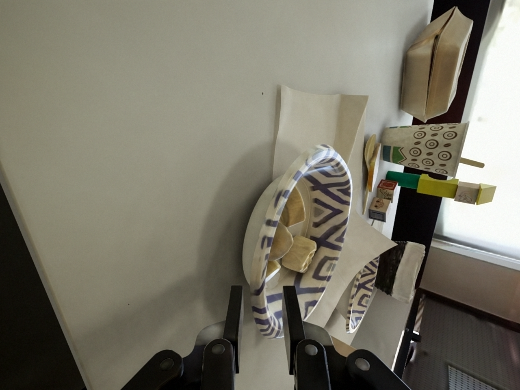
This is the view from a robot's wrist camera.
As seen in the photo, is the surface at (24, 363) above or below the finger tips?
The surface at (24, 363) appears below the finger tips in the photo.

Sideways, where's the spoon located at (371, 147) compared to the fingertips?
It comes to 0.166 metres to the right.

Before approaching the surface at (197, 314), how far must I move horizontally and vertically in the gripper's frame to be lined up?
The sideways and vertical offset from the gripper's axis to the surface at (197, 314) is 0.043 metres to the left and 0.024 metres down.

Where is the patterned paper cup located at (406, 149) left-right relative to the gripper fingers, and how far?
That's 0.231 metres to the right.

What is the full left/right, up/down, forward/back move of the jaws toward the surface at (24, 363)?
Shift 0.305 metres to the left, 0.212 metres down and 0.124 metres forward.

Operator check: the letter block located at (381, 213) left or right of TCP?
Right.

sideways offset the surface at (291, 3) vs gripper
Should be 0.020 metres to the right.

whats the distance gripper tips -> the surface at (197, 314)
approx 0.050 metres

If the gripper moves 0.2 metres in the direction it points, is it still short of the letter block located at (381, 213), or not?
Yes.

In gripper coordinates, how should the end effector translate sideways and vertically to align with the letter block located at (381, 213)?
Aligning the claw with the letter block located at (381, 213) in the gripper's frame takes 0.216 metres to the right and 0.084 metres down.

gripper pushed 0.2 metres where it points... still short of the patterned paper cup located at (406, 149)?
Yes.

